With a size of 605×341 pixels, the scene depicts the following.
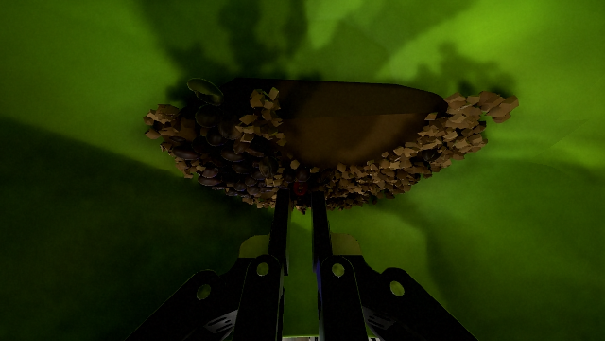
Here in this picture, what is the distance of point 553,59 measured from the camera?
46 mm

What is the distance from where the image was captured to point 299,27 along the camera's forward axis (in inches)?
2.20

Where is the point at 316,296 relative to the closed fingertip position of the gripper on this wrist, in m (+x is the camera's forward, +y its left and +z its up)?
(0.011, -0.009, -0.064)

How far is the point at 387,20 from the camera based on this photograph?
0.053 m

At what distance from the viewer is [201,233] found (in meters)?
0.101

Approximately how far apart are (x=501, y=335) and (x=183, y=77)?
158mm

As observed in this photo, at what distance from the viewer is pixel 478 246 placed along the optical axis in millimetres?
84

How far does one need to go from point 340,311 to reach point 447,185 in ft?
0.257

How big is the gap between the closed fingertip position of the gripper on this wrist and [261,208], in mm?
31

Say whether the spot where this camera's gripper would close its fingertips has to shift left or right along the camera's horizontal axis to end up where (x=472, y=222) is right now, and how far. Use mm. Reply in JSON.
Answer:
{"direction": "right", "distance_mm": 81}

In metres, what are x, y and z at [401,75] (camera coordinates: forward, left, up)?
(0.067, -0.037, 0.036)

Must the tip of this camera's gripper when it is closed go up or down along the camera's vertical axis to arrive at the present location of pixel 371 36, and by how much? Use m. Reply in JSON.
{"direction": "up", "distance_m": 0.060}

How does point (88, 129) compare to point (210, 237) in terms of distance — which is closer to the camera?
point (88, 129)

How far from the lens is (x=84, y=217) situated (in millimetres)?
64

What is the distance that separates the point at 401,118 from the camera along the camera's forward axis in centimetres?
7.0

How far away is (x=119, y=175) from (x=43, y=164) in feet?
0.060

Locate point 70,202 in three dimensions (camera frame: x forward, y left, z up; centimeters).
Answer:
(6.0, 7.7, -1.0)

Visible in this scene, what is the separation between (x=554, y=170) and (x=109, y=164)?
154 mm

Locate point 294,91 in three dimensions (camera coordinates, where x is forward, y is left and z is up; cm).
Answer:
(6.8, 0.3, 3.0)

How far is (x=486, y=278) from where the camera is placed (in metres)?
0.082

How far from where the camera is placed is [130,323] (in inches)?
2.93

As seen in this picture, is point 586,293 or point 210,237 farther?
point 210,237

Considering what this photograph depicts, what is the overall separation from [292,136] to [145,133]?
2.11 inches

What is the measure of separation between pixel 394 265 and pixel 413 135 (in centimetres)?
8.0
